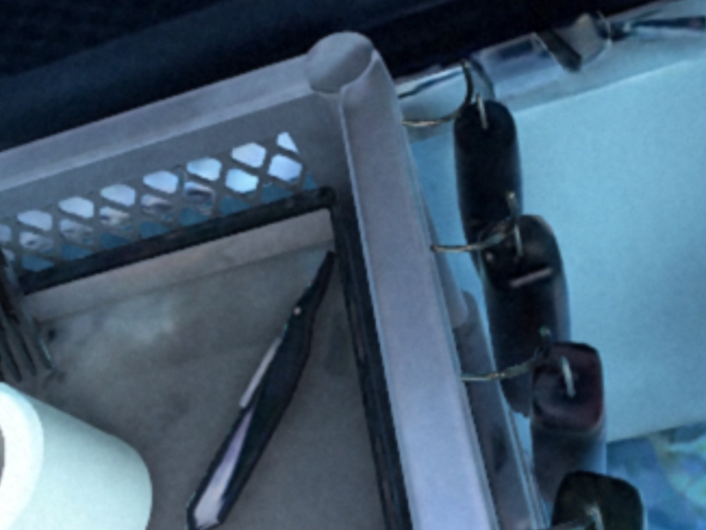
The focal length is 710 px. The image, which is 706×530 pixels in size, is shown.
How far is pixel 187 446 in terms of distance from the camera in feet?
1.137

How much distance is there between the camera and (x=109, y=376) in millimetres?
377

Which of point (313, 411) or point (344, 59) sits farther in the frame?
point (313, 411)

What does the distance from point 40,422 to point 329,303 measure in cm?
13.9

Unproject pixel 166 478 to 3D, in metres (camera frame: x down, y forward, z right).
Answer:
(0.100, 0.343, -0.087)

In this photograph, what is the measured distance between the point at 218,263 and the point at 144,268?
0.038 meters

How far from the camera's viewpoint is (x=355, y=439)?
32.3 centimetres

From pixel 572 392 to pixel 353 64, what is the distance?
0.523 ft

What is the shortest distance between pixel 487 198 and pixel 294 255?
0.111 metres

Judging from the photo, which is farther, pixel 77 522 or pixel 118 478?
pixel 118 478

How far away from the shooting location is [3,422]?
279 millimetres

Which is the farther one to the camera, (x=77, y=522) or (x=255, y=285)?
(x=255, y=285)

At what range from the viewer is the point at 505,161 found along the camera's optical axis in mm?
301

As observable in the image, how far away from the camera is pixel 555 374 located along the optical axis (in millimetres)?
241

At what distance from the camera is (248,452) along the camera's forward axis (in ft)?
1.066

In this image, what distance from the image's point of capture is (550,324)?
0.305 meters

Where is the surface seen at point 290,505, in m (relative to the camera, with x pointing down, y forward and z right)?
(0.106, 0.320, -0.027)

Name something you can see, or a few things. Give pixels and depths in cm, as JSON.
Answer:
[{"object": "black straight razor", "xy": [227, 470], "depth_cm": 32.4}, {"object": "white paper roll", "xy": [18, 528], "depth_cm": 26.3}]
